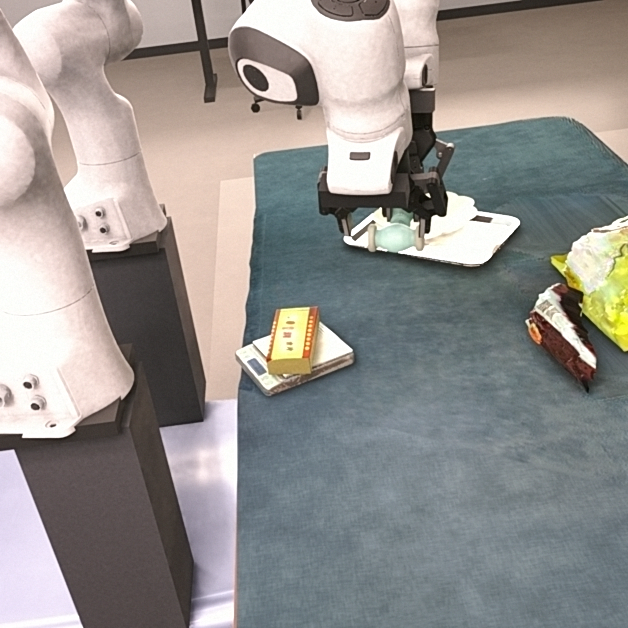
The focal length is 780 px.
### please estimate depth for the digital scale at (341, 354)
97.0cm, roughly.

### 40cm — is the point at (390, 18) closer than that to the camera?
no

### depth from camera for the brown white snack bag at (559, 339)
93.1cm.

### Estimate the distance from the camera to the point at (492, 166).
Depth: 151.7cm.

